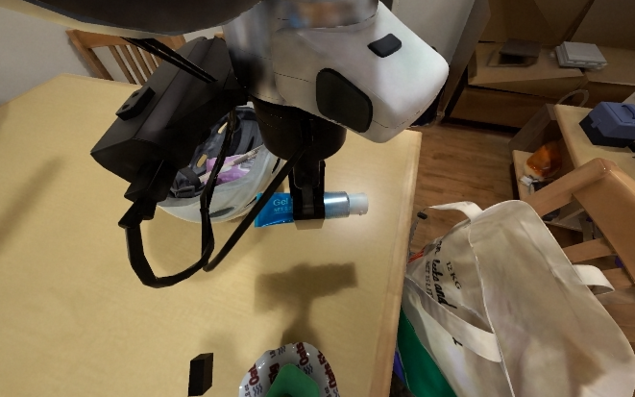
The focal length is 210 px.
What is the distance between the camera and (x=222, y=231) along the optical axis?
41.1cm

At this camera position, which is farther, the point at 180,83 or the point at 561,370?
the point at 561,370

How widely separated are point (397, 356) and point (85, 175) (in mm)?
804

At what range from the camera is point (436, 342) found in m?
0.357

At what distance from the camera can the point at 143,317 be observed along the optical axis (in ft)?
1.116

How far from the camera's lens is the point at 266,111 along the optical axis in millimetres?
138

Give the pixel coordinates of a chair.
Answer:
(98, 39)

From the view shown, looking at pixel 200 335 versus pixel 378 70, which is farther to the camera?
pixel 200 335

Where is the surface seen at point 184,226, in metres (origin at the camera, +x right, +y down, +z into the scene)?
(-0.252, 0.053, 0.424)

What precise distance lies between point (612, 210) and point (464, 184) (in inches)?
45.68

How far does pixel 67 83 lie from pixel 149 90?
3.636 ft

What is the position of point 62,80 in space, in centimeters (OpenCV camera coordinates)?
(-92.2, -43.2, 81.2)

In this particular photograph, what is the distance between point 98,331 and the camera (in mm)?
336

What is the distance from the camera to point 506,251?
1.294 ft

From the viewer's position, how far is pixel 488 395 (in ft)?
0.878

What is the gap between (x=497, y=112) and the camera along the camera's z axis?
1462 mm

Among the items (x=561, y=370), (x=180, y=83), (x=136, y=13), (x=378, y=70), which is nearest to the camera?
(x=136, y=13)
